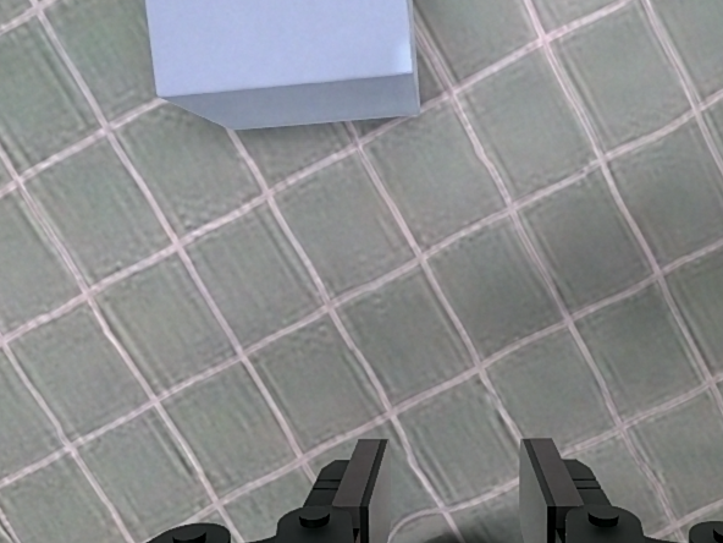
**Find the distance between point <524, 107> and the camera. Tell me briefly.**
It's 0.243 m away.

**Report the depth value at point <134, 263>. Tell me briefly.**
The camera is 0.264 m from point <134, 263>.

**How far does point <500, 3> sit from point <495, 129>? Tell me briefly.**
~0.044 m

**I want to know how far point <325, 151> is from the camera. Tell me briefly.**
It's 0.253 m away.

**Estimate the distance between the camera and point <36, 10>. Tell me briefly.**
The camera is 0.258 m from point <36, 10>.

**Estimate depth: point <495, 129>. Tell me briefly.**
I'd estimate 0.245 m.

